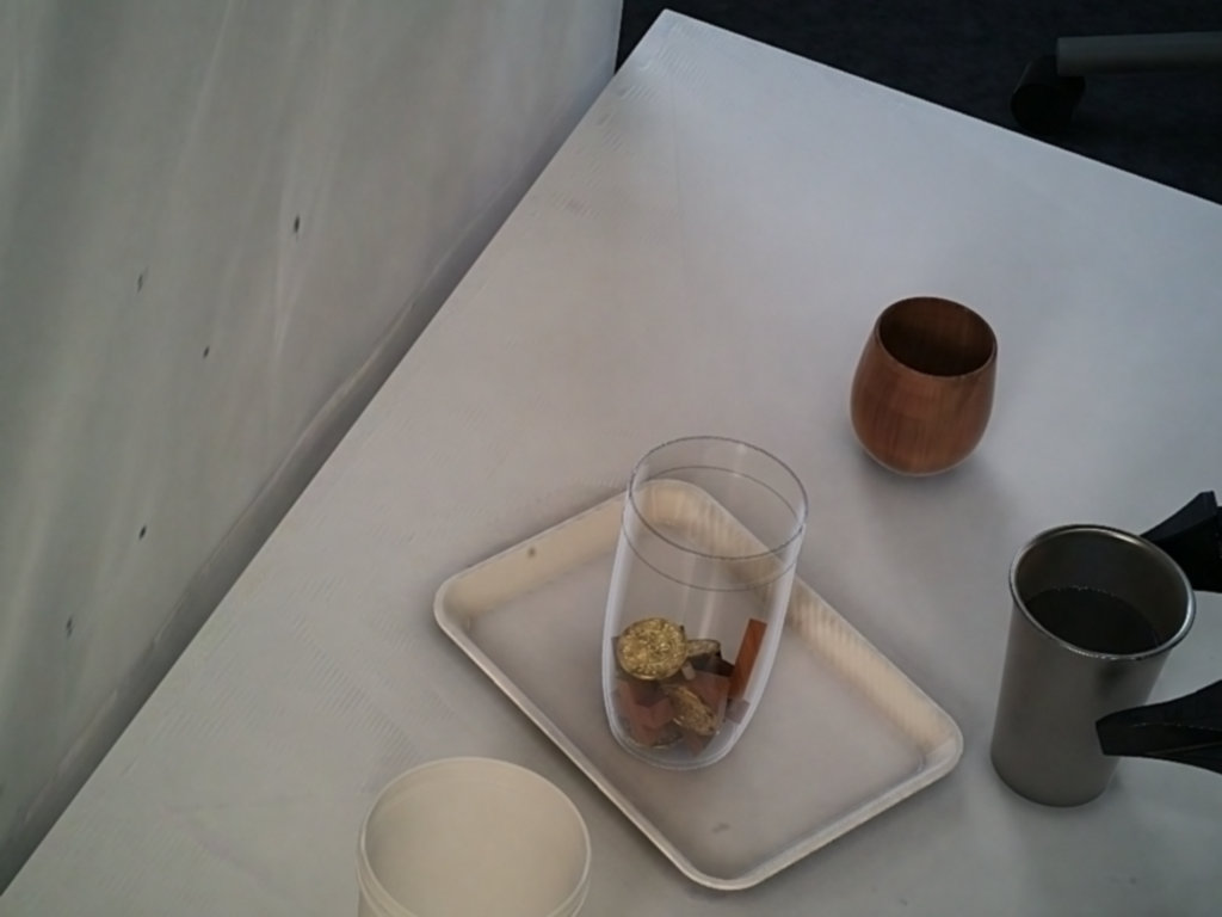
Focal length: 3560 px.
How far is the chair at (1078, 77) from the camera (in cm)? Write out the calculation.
True size ≈ 18.3 cm
Edges: (1010, 104), (1195, 32)
Apparent size = √((1195 - 1010)² + (104 - 32)²) = 199 px
Depth = focal length × true size / apparent size = 3560 × 18.3 / 199 = 327.4 cm
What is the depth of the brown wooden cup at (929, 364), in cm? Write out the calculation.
True size ≈ 9.6 cm
Edges: (902, 473), (946, 299)
Apparent size = √((946 - 902)² + (473 - 299)²) = 179 px
Depth = focal length × true size / apparent size = 3560 × 9.6 / 179 = 190.9 cm
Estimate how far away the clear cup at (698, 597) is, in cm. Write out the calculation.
True size ≈ 16.6 cm
Edges: (664, 767), (730, 439)
Apparent size = √((730 - 664)² + (767 - 439)²) = 335 px
Depth = focal length × true size / apparent size = 3560 × 16.6 / 335 = 176.4 cm
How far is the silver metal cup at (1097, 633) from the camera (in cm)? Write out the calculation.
True size ≈ 14.1 cm
Edges: (1079, 805), (1109, 526)
Apparent size = √((1109 - 1079)² + (805 - 526)²) = 281 px
Depth = focal length × true size / apparent size = 3560 × 14.1 / 281 = 178.6 cm
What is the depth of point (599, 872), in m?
1.697
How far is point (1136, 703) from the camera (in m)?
1.709
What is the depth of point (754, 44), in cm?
218.8
